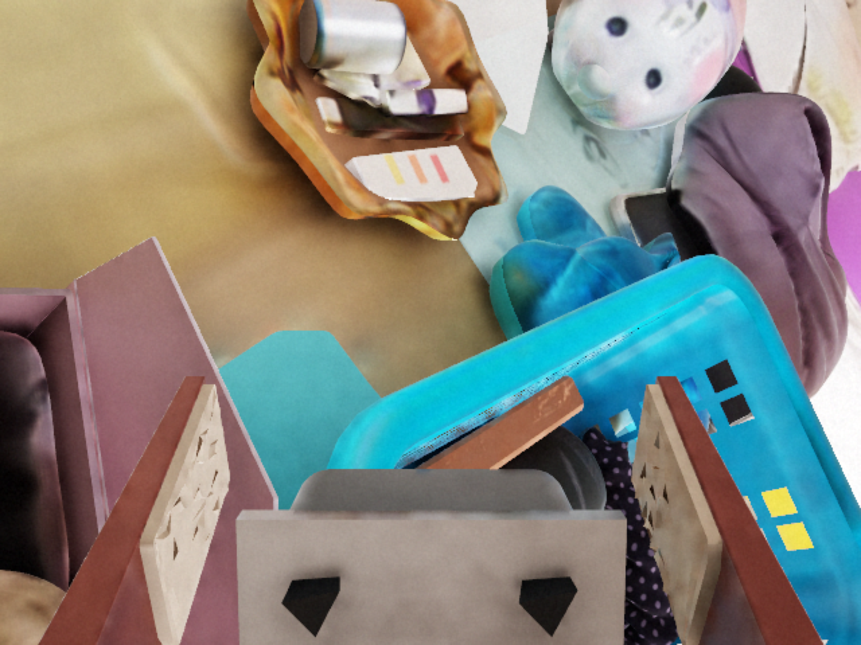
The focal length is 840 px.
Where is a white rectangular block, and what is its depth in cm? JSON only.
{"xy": [419, 180], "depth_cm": 39.6}
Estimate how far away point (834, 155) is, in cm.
154.9
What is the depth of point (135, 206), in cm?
31.9
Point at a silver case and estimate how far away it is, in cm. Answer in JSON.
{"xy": [332, 30], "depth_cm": 36.7}
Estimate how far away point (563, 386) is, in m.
0.34
